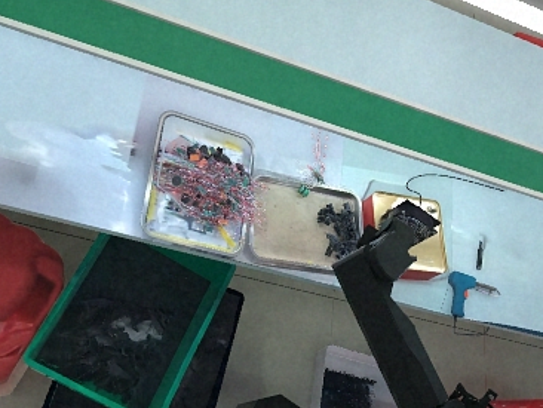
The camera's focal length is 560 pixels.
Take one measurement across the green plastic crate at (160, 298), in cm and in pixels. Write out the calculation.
Real span ≈ 40.8 cm
Opposite edges: (66, 285), (195, 348)
Span in pixels = √((195 − 66)² + (348 − 285)²) = 144 px
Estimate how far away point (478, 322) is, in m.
1.726
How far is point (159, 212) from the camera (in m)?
1.450
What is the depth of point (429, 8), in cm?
207.0
